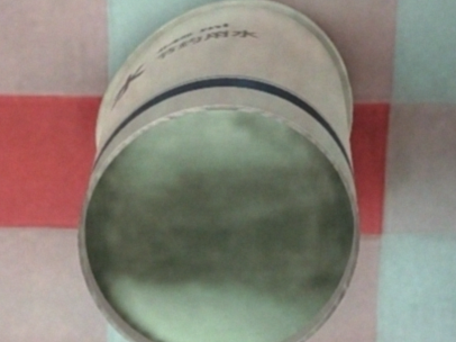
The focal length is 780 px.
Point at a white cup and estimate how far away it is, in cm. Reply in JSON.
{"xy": [204, 123], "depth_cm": 14.3}
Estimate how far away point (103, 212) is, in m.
0.146
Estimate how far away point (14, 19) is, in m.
0.222
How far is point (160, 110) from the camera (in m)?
0.143
